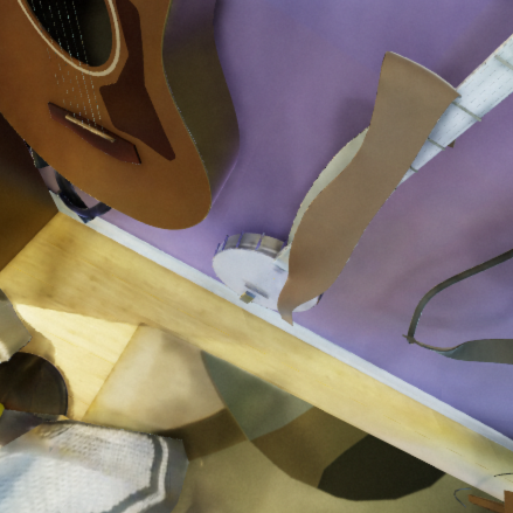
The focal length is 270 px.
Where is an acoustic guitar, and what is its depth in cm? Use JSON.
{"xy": [137, 84], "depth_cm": 30.9}
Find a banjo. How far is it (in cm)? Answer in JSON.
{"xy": [441, 109], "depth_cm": 24.1}
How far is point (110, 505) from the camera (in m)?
0.741
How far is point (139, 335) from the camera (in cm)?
96.9
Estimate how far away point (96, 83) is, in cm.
32.9
